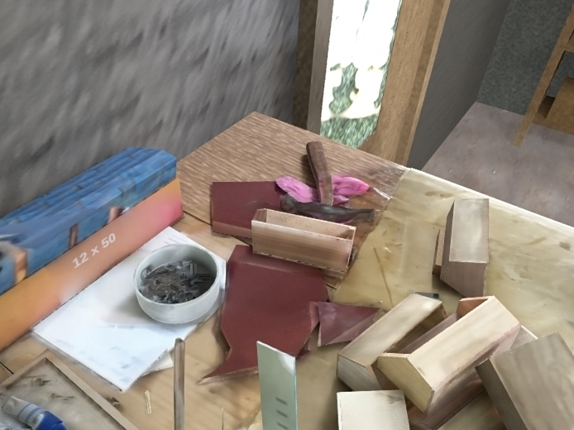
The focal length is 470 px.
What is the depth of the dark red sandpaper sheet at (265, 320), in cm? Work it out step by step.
Actual size: about 10.3 cm
Edges: (222, 311), (311, 331)
Size in the image = sqrt((311 - 222)^2 + (331 - 311)^2) = 91 px
Depth = focal length * actual size / size in the image = 470 * 10.3 / 91 = 53.2 cm
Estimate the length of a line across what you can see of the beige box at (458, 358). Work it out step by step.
Actual size: about 6.4 cm
Edges: (433, 327), (474, 378)
Size in the image = sqrt((474 - 433)^2 + (378 - 327)^2) = 65 px
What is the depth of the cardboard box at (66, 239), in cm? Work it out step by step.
Actual size: about 11.7 cm
Edges: (36, 198), (96, 279)
Size in the image = sqrt((96 - 36)^2 + (279 - 198)^2) = 101 px
Depth = focal length * actual size / size in the image = 470 * 11.7 / 101 = 54.4 cm
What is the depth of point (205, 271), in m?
0.57
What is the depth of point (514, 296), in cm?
56.7
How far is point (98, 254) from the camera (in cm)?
55.8
